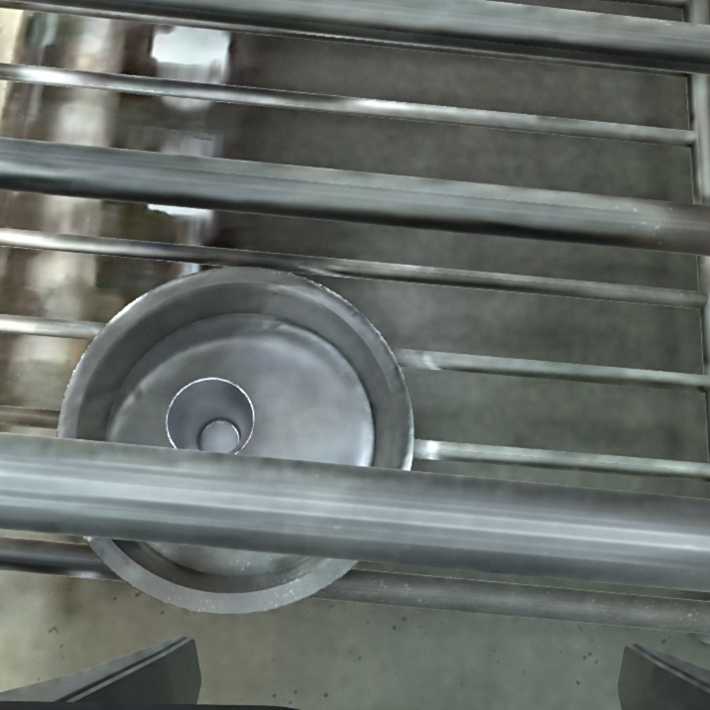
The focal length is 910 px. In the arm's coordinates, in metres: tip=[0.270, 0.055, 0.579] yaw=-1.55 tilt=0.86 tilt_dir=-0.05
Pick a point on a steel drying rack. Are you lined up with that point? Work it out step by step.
Steel drying rack: pixel (297, 522)
Going straight down, the gripper lands at: (353, 631)
Error right in the picture ≈ -0.024 m
Error up in the picture ≈ 0.032 m
Picture right, in the arm's axes = (cos(yaw), sin(yaw)) = (cos(-1.55), sin(-1.55)) = (0.021, -1.000)
Picture up, in the arm's axes = (-sin(yaw), cos(yaw)) = (1.000, 0.021)
Move = error right × picture right + error up × picture up = -0.024 × (0.021, -1.000) + 0.032 × (1.000, 0.021) = (0.031, 0.025) m
New position = tip + move = (0.270, 0.055) + (0.031, 0.025) = (0.301, 0.080) m
Length of the move = √(0.031² + 0.025²) = 0.040 m
Lined up (within 0.02 m)? 0.040 ≥ 0.02, so no
